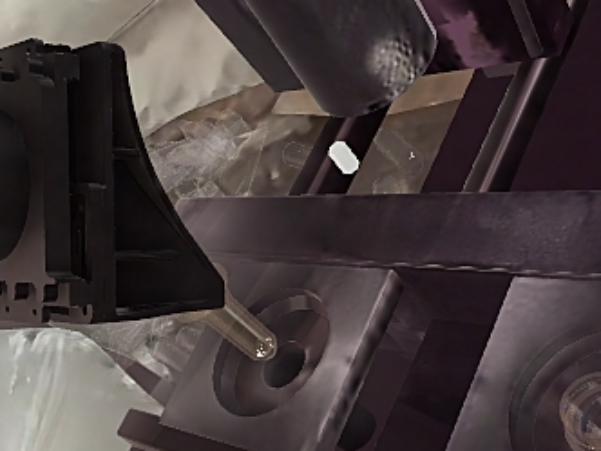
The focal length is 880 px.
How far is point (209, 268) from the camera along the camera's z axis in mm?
371

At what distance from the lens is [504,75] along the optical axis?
2.874ft

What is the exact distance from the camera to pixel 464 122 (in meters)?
0.868

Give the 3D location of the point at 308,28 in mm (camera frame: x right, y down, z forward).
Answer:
(3, -101, 470)

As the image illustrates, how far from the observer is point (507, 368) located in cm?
33.3

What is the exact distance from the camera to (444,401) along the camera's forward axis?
393mm

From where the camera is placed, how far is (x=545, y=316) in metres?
0.338

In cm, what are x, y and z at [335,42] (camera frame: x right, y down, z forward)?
(1.7, -9.5, 47.6)

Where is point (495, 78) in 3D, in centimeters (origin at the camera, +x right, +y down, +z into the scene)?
(18.4, -13.8, 88.2)

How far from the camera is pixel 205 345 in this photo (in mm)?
445

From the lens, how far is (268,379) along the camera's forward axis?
43.1 centimetres

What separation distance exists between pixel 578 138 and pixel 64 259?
570 mm

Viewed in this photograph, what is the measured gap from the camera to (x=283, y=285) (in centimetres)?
43.6
